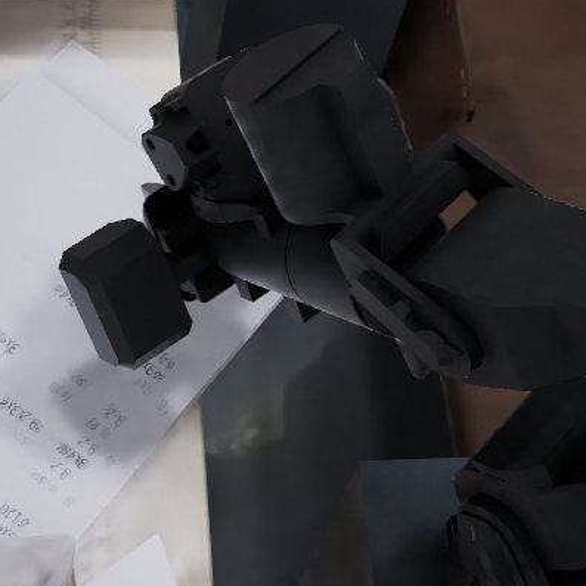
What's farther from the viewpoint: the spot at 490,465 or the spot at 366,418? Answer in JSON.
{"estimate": "spot at 366,418"}
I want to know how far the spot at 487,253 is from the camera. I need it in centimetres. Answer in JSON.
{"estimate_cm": 65.6}
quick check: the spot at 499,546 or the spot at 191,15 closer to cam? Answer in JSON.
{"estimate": "spot at 499,546"}
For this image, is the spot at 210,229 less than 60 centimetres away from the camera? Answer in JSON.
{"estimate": false}
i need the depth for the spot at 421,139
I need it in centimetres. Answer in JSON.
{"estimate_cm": 135.8}
